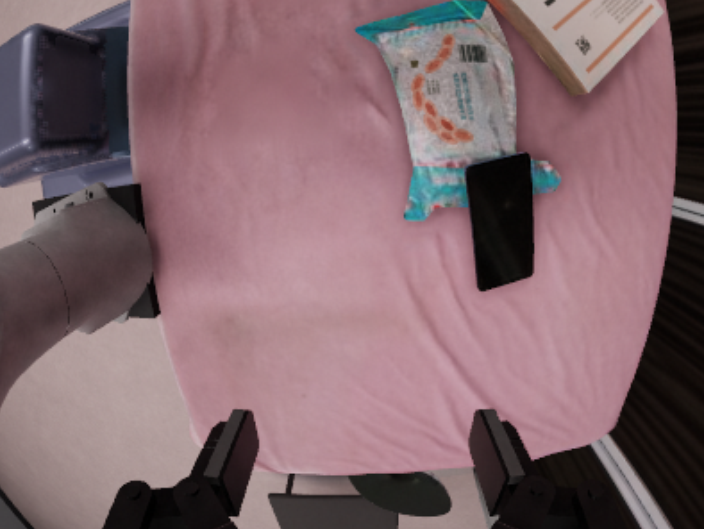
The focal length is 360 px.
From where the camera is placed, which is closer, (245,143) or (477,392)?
(245,143)

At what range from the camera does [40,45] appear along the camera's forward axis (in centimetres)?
30.9

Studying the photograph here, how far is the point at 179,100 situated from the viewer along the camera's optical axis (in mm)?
352

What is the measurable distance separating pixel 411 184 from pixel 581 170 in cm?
21.1

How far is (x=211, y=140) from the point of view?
365mm

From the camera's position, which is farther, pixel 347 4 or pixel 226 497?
pixel 347 4

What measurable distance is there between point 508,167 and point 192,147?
0.34 meters

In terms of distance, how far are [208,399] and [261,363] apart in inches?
4.53

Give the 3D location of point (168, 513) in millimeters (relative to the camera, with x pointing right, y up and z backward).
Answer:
(-54, -72, -79)

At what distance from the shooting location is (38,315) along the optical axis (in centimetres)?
22.4

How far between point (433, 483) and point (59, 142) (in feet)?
3.83

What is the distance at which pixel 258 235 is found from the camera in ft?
1.30

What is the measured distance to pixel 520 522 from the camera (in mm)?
71

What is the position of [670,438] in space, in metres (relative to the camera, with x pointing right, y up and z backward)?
(0.674, -0.363, -0.489)

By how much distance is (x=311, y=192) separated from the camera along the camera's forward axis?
0.38 metres

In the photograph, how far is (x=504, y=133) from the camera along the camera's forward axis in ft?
1.09

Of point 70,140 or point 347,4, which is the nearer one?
point 347,4

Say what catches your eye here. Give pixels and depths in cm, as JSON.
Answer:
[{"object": "black smartphone", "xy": [490, 222], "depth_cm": 36.5}]
